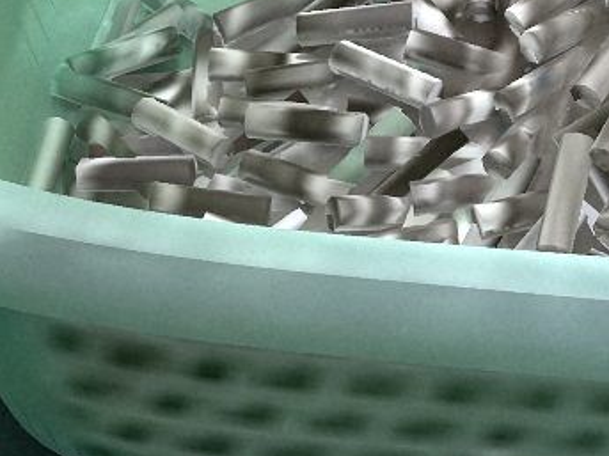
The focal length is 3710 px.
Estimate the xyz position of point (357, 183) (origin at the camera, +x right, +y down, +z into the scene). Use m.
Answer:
(0.008, -0.006, 0.527)

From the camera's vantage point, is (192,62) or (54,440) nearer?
(54,440)

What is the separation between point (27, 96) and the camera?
0.55 metres

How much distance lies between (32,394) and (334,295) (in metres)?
0.07

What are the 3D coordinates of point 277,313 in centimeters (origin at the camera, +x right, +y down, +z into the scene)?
(-0.3, 1.0, 43.7)

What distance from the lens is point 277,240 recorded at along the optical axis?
1.441 feet

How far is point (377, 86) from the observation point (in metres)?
0.53

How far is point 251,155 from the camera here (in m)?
0.53

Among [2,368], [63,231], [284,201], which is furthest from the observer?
[284,201]

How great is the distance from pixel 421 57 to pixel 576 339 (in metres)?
0.11

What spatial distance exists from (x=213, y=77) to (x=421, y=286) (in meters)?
0.12

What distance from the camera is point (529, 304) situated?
431 mm

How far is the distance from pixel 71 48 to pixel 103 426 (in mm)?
92

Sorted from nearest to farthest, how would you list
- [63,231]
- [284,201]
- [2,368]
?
[63,231]
[2,368]
[284,201]

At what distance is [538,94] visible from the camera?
0.52 m

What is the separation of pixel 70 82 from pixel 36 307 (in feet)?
0.36

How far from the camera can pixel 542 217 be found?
514mm

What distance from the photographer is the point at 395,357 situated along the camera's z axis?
43.9 centimetres

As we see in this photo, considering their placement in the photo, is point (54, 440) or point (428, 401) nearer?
point (428, 401)

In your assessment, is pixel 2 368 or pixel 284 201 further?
pixel 284 201

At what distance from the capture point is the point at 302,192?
52.7 centimetres

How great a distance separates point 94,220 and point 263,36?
116mm

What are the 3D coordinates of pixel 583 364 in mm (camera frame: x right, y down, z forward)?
(33, 16, 434)
